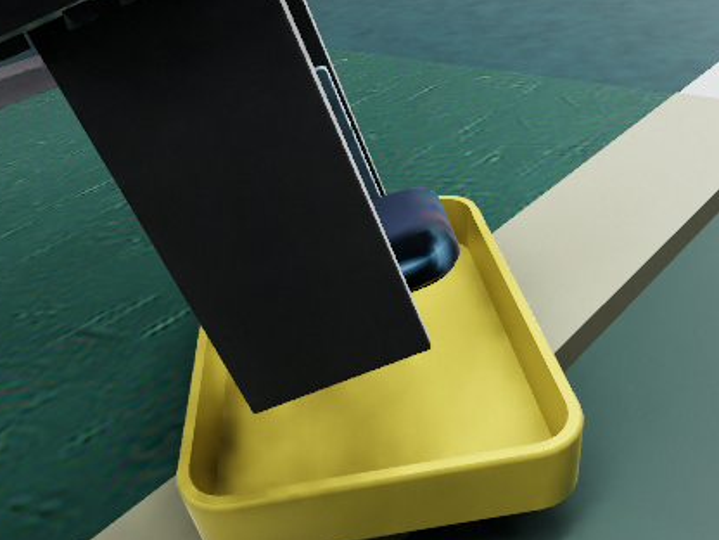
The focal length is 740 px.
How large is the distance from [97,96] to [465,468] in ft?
0.262

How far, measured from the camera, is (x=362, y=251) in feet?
0.351

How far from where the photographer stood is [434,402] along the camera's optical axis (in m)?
0.156

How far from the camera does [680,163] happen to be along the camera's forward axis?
0.232 m

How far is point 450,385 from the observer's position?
0.160m

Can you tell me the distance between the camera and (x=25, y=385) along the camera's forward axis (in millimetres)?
185

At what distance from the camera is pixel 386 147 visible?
0.275m

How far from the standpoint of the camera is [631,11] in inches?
14.66

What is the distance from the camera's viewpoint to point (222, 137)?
0.097m

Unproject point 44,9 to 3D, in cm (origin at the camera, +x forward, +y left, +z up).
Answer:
(7.0, 3.1, 2.6)

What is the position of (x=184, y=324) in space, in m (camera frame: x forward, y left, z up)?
(0.198, 0.047, -0.014)

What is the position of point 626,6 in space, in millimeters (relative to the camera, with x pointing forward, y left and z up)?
(381, -138, 138)

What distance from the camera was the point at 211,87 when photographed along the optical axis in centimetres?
9.3
